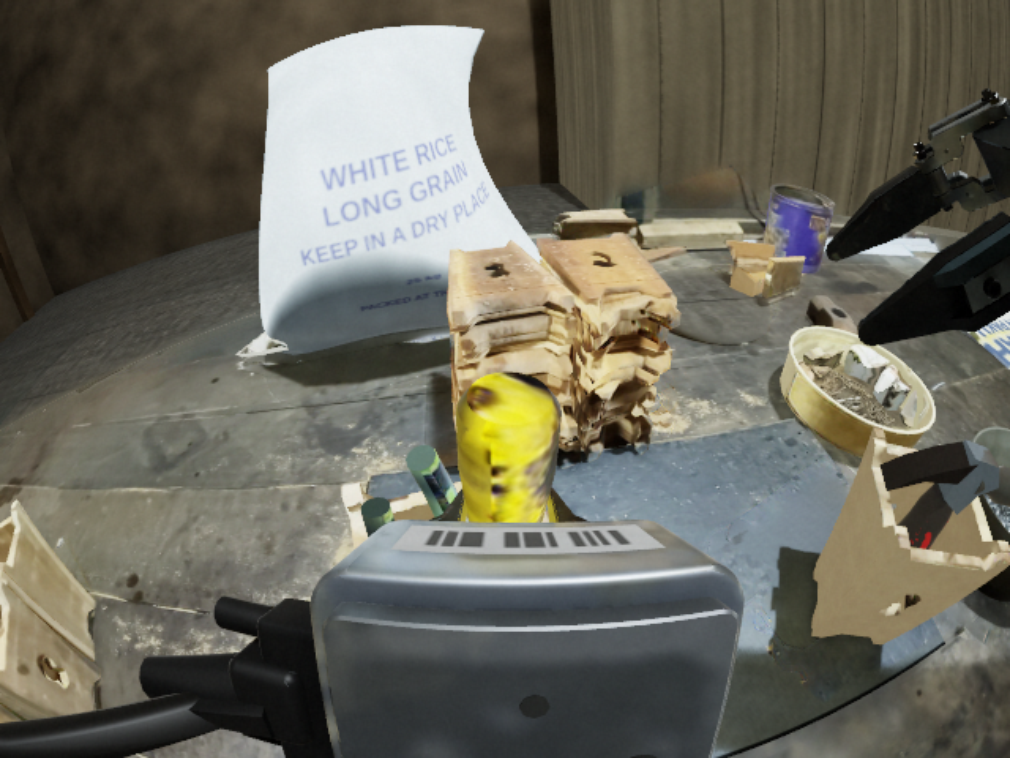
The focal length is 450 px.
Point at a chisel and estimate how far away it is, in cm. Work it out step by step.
Location: (505, 474)
Edge pixels: (457, 446), (558, 446)
Size in pixels = 558 - 457 = 101 px
True size ~ 3.4 cm
Distance = focal length * true size / size in pixels = 450 * 3.4 / 101 = 15.1 cm
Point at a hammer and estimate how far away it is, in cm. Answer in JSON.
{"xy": [960, 480], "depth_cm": 17.6}
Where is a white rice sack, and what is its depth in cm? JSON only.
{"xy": [401, 101], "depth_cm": 50.1}
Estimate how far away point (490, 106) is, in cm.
152.0
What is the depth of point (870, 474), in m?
0.243
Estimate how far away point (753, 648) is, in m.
0.284
